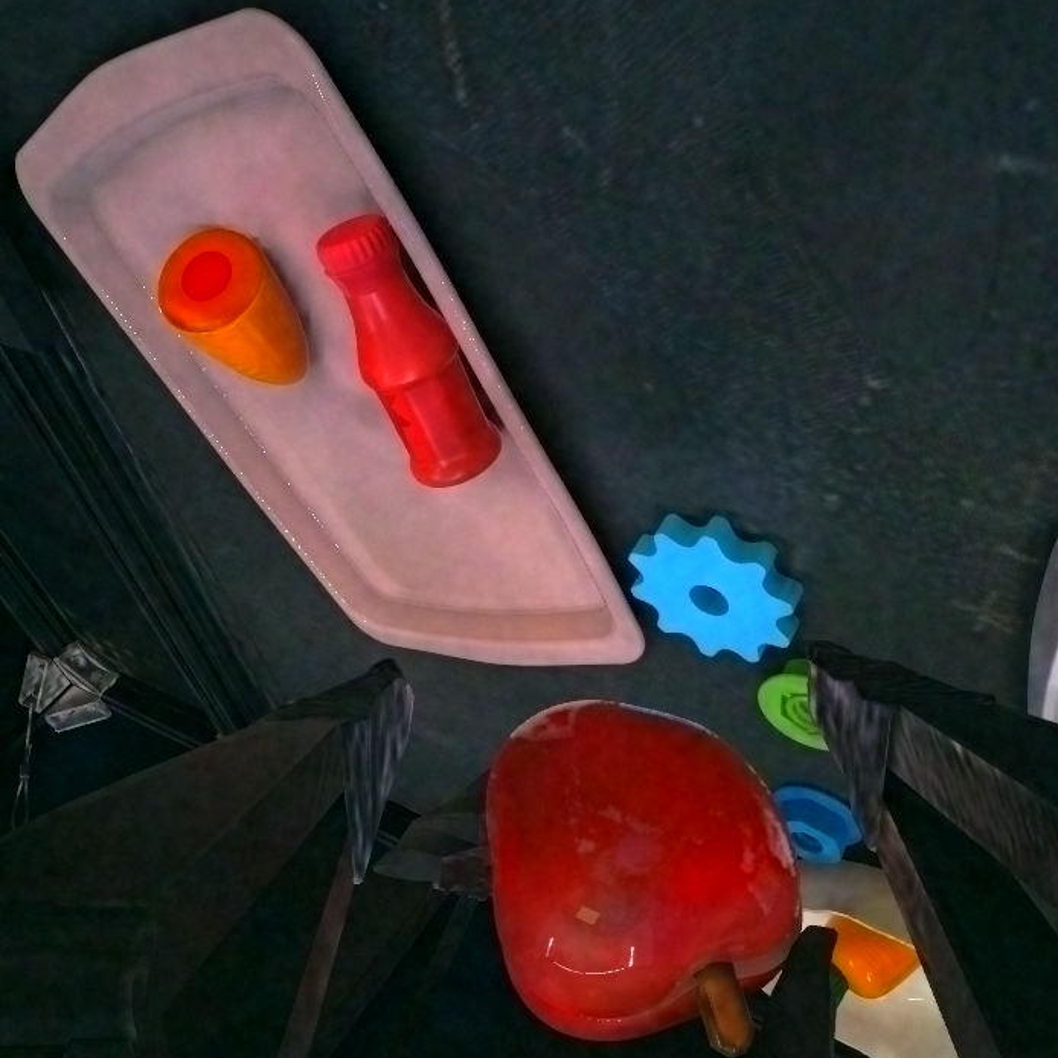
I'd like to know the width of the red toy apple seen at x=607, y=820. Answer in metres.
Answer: About 0.047 m.
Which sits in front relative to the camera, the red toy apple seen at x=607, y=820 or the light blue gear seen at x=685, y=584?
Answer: The red toy apple is nearer the lens.
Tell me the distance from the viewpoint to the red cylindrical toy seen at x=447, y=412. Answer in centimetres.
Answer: Looks like 26.9 cm.
